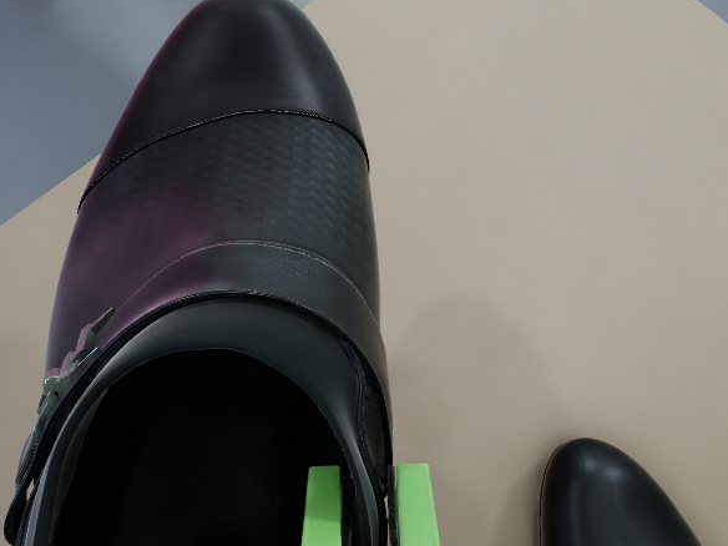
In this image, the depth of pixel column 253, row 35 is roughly 23.9cm.
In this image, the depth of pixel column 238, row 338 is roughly 13.1cm.
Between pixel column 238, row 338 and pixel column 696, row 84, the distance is 42.3cm.
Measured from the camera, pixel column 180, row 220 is 19.0cm away.
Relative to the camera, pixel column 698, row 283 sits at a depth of 41.0cm.
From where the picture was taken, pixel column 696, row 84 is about 46.1cm away.
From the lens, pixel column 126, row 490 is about 19.4cm away.
